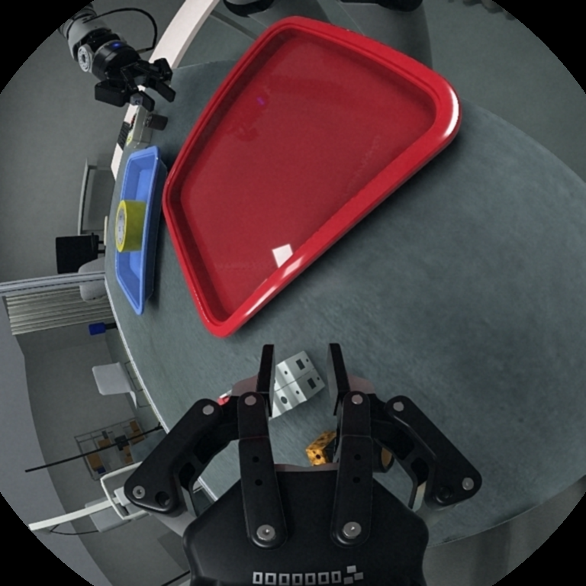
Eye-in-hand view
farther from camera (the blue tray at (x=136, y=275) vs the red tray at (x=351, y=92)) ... The blue tray
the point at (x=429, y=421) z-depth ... 8.2 cm
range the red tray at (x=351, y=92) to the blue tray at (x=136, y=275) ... 55.2 cm
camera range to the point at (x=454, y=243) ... 13.0 cm
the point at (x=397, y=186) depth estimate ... 12.9 cm
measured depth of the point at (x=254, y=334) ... 25.5 cm
